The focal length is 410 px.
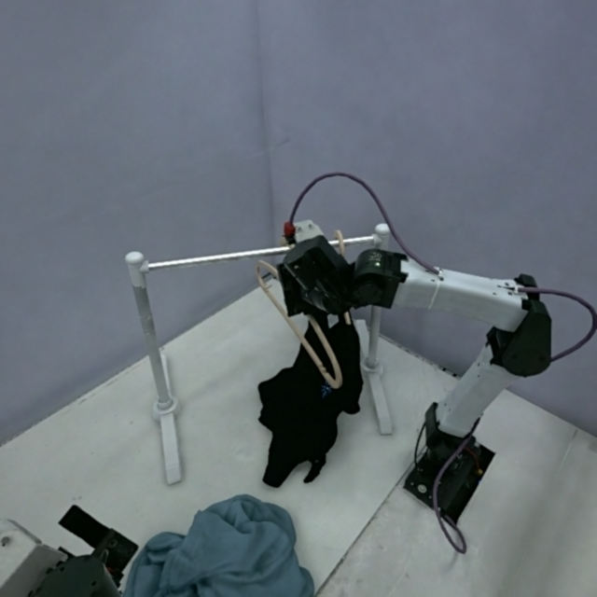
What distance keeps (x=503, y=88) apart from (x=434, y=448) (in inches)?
26.33

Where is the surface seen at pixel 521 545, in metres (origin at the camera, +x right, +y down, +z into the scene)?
(0.411, 0.454, 0.759)

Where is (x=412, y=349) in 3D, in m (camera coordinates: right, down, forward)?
(0.332, 0.148, 1.197)

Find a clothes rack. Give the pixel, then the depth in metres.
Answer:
[164, 411], 0.956 metres

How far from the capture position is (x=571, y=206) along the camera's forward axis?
75.3 centimetres

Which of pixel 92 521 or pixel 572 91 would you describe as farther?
pixel 572 91

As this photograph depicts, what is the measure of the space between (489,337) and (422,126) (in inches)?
18.62

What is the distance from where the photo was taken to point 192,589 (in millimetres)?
639

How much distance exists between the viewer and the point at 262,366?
43.57 inches

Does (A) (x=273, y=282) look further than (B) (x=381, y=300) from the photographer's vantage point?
Yes

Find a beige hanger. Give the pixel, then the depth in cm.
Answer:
(336, 367), 74.6 cm

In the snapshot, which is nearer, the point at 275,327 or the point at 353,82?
the point at 353,82

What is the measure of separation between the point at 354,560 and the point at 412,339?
606mm

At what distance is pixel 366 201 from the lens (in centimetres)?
106.3

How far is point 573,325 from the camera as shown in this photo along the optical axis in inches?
33.50

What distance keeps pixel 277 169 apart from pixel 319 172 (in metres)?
0.165

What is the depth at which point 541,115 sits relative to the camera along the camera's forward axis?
71.9 cm

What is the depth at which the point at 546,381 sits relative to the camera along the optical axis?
3.130 feet

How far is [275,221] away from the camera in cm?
134.9
